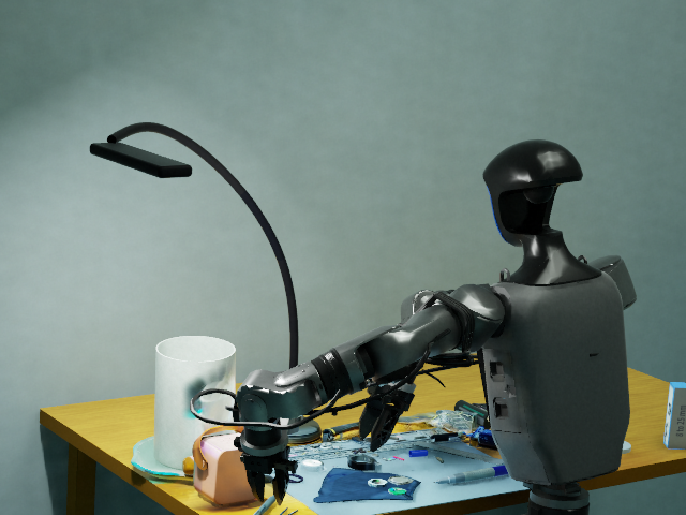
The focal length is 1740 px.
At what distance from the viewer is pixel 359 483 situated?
2564 millimetres

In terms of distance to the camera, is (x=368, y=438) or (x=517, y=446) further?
(x=368, y=438)

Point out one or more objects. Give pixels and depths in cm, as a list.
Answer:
- clear plastic bag [453, 422]: 285.3 cm
- desk lamp [165, 168]: 220.4 cm
- dark navy cloth [338, 482]: 256.2 cm
- black watch case [358, 460]: 266.3 cm

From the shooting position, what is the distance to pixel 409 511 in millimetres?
2490

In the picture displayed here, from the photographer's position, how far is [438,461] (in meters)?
2.696

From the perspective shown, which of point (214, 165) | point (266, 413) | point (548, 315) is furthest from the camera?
point (214, 165)

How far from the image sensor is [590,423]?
245.9 centimetres

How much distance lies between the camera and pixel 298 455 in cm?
267.1

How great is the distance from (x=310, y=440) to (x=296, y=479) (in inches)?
6.35

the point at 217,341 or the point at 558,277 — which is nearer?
the point at 558,277

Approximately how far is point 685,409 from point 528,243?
0.531 meters

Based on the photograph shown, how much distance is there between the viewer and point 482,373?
2497 mm

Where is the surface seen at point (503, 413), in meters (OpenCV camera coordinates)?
(0.228, 0.222, 2.474)

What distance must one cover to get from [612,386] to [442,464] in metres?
0.338

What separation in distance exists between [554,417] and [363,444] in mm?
424

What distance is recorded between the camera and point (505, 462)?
98.73 inches

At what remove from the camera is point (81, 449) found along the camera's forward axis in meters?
2.710

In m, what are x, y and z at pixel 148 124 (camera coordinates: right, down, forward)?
(-0.276, -0.188, 2.470)
